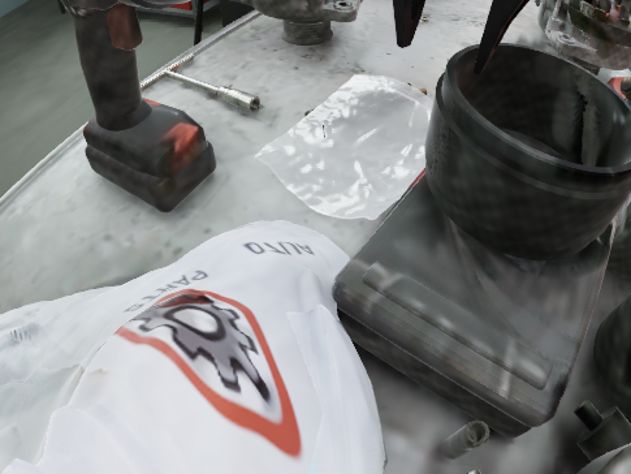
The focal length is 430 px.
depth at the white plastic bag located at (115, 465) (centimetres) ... 8.5
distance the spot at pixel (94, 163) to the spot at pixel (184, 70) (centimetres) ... 16.9
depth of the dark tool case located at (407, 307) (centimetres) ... 18.8
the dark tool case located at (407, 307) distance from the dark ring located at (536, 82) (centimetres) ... 16.8
